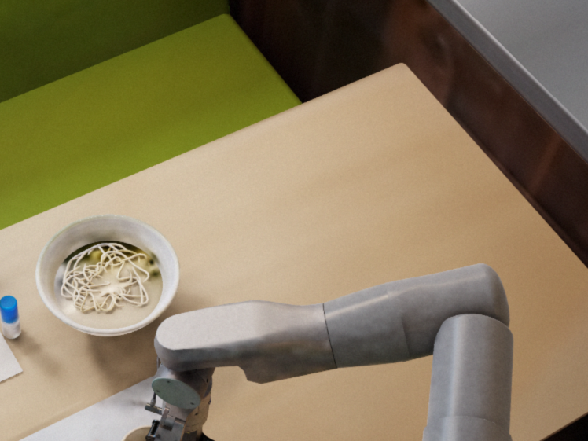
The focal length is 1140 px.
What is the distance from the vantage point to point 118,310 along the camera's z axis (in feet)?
5.35

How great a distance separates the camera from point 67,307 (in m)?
1.62

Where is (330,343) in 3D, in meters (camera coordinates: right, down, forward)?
(0.040, 0.134, 1.240)

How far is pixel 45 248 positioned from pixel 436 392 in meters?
0.70

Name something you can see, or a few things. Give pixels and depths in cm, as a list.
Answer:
- white bowl [141,271]: 167.6 cm

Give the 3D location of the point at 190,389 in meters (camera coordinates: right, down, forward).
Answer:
(-0.113, 0.185, 1.246)

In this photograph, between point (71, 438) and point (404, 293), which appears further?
point (71, 438)

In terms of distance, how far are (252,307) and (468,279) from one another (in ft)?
0.78

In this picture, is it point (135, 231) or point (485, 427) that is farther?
point (135, 231)

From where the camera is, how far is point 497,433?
1.13m

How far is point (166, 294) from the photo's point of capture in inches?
64.63

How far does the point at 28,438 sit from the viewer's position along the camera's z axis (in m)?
1.56

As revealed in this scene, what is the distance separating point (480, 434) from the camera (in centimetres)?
112.4

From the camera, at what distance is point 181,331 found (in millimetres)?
1241

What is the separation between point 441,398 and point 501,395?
0.198 feet

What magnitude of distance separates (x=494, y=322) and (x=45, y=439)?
68.9 cm

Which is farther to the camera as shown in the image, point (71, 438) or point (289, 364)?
point (71, 438)

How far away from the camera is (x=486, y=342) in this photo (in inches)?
46.90
